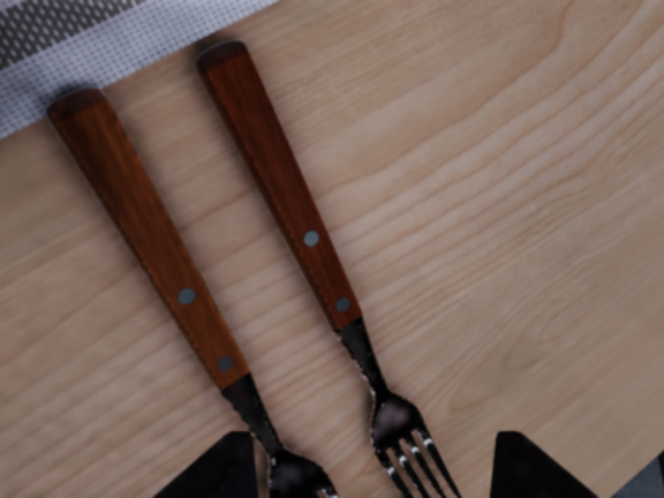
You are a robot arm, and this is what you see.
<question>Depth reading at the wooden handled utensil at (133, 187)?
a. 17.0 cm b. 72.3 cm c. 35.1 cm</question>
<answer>a</answer>
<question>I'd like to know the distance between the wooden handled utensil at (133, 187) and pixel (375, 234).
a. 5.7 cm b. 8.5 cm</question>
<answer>b</answer>
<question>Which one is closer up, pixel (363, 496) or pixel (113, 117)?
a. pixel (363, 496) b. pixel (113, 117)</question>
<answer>b</answer>
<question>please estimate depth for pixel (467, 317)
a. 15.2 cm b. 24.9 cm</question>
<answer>b</answer>
